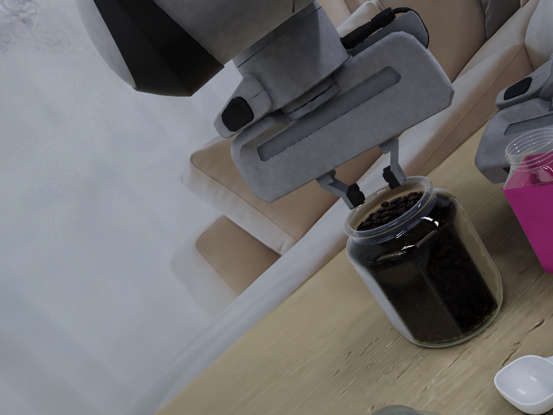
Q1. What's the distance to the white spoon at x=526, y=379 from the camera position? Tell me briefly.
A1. Seen from the camera, the white spoon at x=526, y=379 lies at a depth of 0.356 m.

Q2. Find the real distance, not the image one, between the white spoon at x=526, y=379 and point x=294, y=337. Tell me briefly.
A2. The vector from the white spoon at x=526, y=379 to point x=294, y=337 has a length of 0.308 m.

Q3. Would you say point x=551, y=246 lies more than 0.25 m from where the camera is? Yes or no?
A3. Yes

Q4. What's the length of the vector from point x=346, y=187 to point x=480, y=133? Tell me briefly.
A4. The real-world distance between point x=346, y=187 and point x=480, y=133 is approximately 0.487 m.

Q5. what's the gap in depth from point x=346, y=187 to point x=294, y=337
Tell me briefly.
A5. Subtracting the depth of point x=346, y=187 from that of point x=294, y=337 gives 0.167 m.

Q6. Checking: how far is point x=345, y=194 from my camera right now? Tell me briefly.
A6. In camera coordinates, point x=345, y=194 has a depth of 0.433 m.

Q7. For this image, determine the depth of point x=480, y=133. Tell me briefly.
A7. From where the picture was taken, point x=480, y=133 is about 0.816 m away.

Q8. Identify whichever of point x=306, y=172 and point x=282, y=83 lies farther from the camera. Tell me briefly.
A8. Between point x=306, y=172 and point x=282, y=83, the one lying at greater depth is point x=306, y=172.

